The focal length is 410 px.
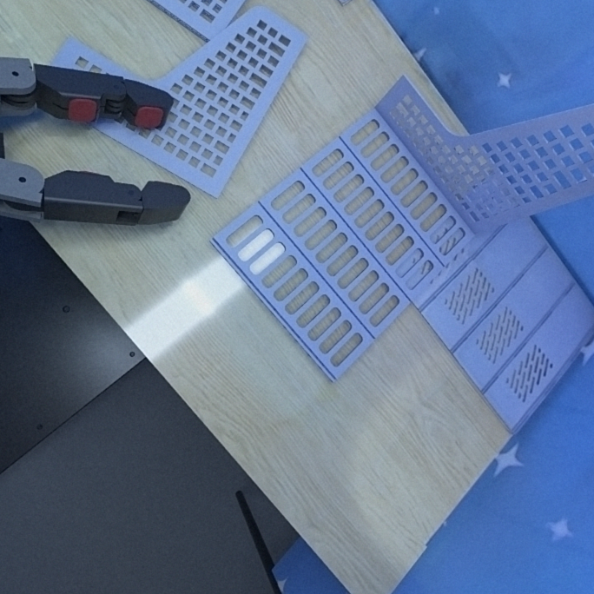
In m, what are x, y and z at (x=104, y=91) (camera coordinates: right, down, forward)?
(-0.212, -0.227, 0.444)

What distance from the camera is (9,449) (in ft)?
2.382

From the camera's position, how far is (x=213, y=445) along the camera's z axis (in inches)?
48.36

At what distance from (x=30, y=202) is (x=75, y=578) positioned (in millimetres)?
1155

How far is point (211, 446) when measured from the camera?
4.025ft

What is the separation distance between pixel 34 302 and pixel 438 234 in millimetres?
723

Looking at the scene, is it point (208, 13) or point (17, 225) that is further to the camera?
point (17, 225)

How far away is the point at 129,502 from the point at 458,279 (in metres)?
1.063

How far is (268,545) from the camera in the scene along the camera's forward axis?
125.4 cm

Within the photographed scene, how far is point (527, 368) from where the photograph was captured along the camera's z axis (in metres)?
0.661

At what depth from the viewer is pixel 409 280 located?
2.012ft

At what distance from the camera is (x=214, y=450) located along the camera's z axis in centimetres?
122.9

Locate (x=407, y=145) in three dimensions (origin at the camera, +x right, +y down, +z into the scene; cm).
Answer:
(16.8, -23.0, 62.0)

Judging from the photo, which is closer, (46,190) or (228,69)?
(46,190)

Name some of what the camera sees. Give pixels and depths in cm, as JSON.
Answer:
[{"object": "slotted rectangular panel", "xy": [335, 214], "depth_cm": 58.2}]

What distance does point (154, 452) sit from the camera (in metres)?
1.179

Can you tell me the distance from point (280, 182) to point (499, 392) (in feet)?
1.505

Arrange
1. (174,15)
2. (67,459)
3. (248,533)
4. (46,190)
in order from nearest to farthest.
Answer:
(46,190) < (174,15) < (67,459) < (248,533)
